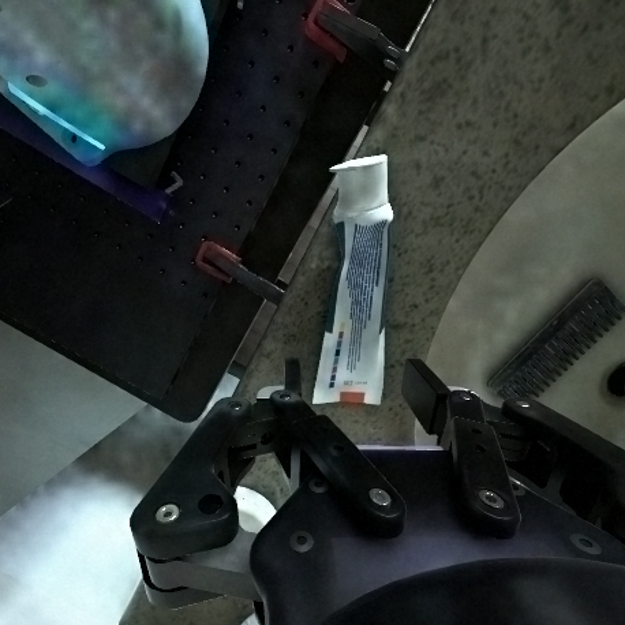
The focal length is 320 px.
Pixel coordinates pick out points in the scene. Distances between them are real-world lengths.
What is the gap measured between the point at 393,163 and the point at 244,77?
179 millimetres

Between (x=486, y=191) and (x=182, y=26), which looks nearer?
(x=486, y=191)

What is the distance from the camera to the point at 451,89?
0.724ft

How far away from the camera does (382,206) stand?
0.646 feet

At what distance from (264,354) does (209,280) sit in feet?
0.43

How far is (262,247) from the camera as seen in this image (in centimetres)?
33.7

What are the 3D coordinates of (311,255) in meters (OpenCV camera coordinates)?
(-0.004, -0.034, 0.228)

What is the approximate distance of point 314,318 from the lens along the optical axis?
0.23 meters

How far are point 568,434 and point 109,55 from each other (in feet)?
0.99

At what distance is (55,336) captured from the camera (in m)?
0.33

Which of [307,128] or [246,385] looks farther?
[307,128]

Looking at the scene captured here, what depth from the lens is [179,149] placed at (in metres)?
0.31

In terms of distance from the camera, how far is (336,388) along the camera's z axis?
0.759ft

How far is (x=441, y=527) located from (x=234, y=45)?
1.235ft

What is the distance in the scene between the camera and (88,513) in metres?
0.34

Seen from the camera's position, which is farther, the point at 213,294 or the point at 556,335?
the point at 556,335

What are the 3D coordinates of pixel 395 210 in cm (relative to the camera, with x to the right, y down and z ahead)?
(5.0, -6.1, 22.6)
